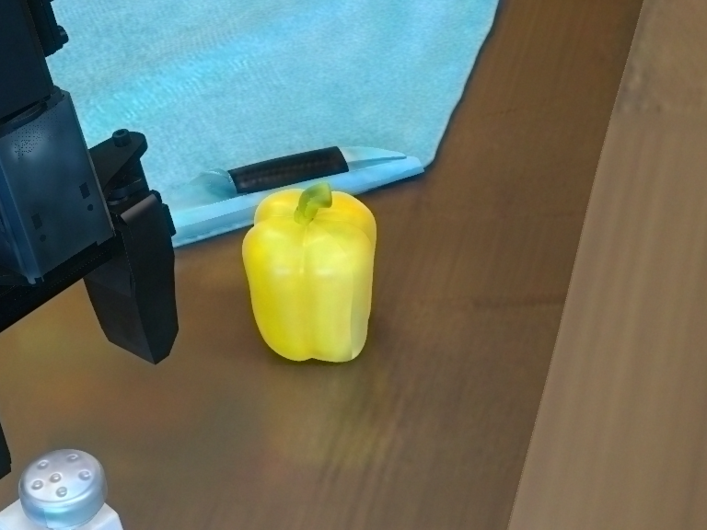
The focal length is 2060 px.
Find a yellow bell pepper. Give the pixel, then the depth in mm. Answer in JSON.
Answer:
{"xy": [321, 247], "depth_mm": 708}

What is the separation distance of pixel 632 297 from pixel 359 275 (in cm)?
16.6

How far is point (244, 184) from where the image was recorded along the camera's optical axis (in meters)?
0.802

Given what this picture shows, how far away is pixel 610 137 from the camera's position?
0.619m

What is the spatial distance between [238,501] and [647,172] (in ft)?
0.607

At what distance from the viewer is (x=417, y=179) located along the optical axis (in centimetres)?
81.9

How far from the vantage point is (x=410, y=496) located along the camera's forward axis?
688 millimetres

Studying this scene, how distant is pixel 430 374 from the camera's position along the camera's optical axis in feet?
2.403

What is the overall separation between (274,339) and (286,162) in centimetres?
9.9

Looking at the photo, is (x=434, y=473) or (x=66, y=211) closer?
(x=66, y=211)

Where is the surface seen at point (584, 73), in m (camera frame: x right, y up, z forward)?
(0.097, 0.080, 0.867)

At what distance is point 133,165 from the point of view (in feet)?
1.896

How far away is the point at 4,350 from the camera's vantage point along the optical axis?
0.758m

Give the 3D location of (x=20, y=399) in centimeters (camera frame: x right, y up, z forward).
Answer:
(-11.9, -4.8, 73.7)

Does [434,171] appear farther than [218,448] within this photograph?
Yes

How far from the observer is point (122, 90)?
2.842 feet

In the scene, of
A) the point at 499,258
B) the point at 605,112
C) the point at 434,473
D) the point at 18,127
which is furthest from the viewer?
the point at 605,112

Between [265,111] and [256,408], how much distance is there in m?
0.174
